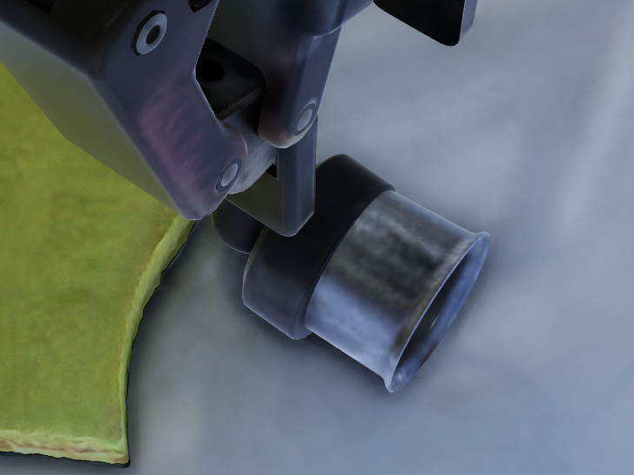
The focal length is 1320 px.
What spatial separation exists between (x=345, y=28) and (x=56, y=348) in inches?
4.91

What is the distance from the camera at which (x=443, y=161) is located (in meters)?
0.34

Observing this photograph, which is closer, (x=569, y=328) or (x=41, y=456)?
(x=41, y=456)

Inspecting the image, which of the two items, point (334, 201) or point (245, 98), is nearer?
point (245, 98)

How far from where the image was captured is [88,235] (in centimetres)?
30.3

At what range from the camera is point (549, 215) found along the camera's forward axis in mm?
336

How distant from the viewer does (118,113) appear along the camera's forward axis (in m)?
0.15

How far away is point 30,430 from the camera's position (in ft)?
0.92

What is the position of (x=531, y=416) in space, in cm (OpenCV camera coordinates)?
(5.1, 4.2, 31.2)

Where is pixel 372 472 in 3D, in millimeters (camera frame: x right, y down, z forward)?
(13, 54, 304)

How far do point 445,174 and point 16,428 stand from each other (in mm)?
126

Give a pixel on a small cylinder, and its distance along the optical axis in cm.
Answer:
(371,308), 28.7 cm

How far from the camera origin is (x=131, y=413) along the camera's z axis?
30.9cm

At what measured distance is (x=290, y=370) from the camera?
0.32 meters

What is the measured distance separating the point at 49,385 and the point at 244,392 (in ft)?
0.16

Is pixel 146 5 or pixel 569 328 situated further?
pixel 569 328

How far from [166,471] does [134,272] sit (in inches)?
1.81

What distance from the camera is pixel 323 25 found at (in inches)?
7.28
